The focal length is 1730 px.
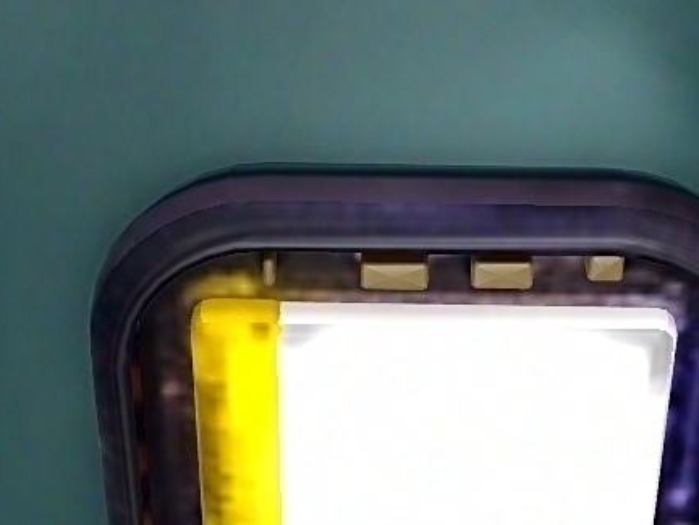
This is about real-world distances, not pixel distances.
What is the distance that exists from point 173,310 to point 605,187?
0.102 feet

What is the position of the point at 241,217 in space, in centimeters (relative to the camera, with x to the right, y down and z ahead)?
(-0.7, -0.3, 11.5)

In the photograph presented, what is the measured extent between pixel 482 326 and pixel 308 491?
1.9 centimetres

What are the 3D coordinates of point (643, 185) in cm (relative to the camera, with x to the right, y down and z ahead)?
(2.0, -0.5, 11.7)

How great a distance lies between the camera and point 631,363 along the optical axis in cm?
12.0

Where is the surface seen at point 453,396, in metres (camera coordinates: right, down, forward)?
(0.007, 0.009, 0.122)

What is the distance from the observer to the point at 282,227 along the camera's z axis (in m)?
0.12

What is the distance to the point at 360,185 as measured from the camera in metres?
0.12

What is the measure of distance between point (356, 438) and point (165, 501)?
0.02 m

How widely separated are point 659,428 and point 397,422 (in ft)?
0.06

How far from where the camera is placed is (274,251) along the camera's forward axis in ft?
0.39

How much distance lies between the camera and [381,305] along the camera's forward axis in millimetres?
121

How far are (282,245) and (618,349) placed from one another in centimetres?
2.4

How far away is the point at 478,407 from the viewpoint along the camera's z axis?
0.12 meters

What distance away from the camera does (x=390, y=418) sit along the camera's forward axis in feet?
0.40

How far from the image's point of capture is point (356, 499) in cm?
12.7

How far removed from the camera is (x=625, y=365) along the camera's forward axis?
120 mm
